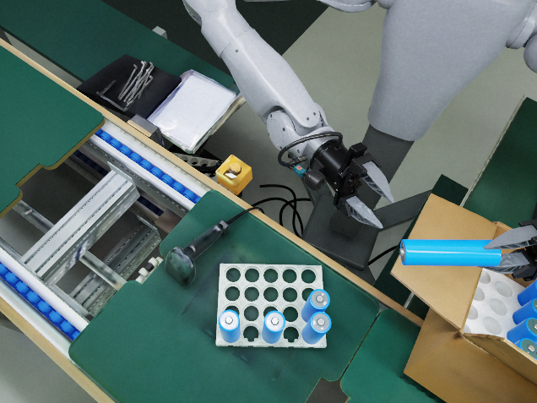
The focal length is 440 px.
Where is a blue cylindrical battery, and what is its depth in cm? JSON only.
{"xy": [418, 257], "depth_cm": 65.1}
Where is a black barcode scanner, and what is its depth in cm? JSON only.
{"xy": [183, 262], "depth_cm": 93.3}
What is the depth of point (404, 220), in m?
1.803
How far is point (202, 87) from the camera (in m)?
1.295
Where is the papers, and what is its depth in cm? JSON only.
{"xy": [177, 121], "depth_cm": 123.3}
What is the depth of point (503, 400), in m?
0.745
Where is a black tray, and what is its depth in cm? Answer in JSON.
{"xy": [143, 93], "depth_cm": 126.9}
